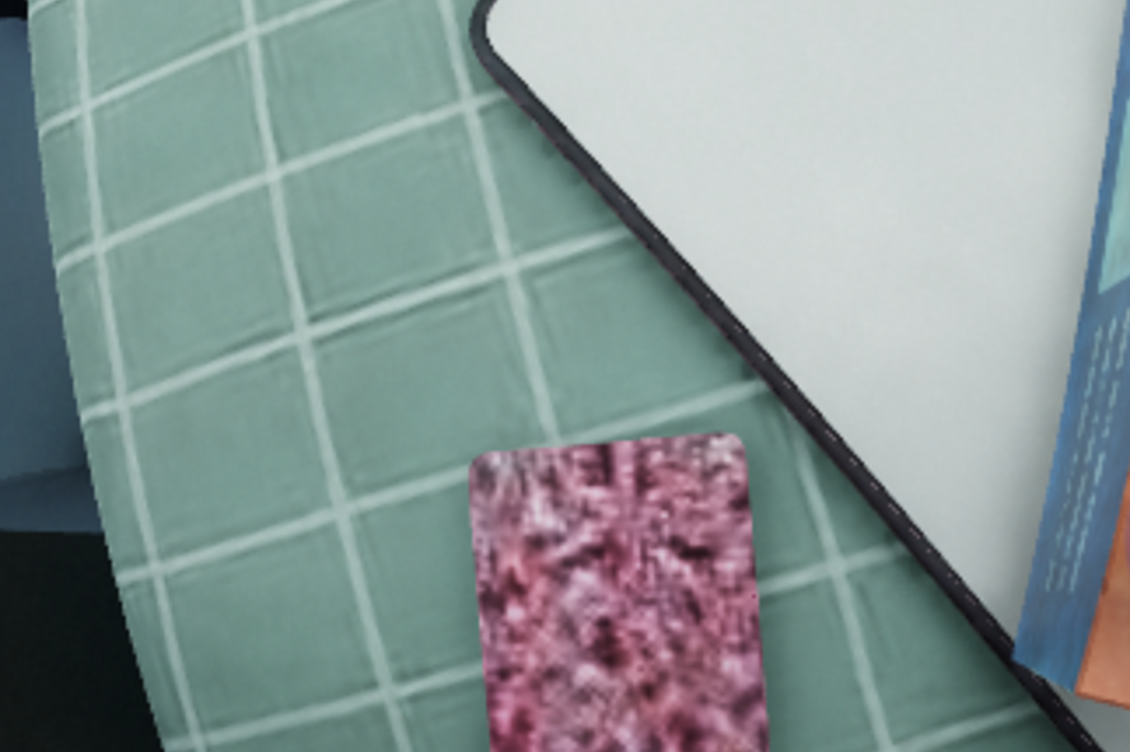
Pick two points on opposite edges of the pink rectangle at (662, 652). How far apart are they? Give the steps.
Real size ≈ 5.6 cm
Endpoints: (482, 667), (761, 645)
Apparent size = √((761 - 482)² + (667 - 645)²) = 280 px
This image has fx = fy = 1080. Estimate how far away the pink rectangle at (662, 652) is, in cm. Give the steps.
Depth = focal length × real size / apparent size = 1080 × 5.6 / 280 = 21.6 cm
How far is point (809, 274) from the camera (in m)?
0.209
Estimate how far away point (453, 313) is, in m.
0.219
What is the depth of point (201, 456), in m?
0.220
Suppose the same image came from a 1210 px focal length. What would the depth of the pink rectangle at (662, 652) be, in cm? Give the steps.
Depth = focal length × real size / apparent size = 1210 × 5.6 / 280 = 24.2 cm
